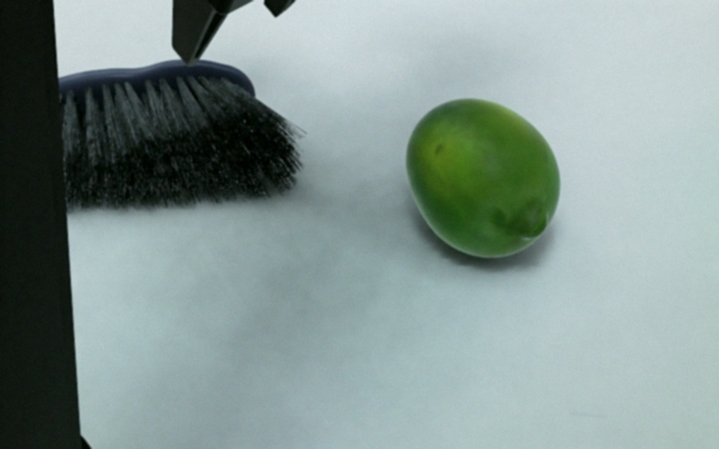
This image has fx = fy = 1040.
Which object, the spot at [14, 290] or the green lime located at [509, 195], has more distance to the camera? the green lime located at [509, 195]
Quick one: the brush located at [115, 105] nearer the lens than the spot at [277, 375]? no
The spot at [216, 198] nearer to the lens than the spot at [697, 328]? no
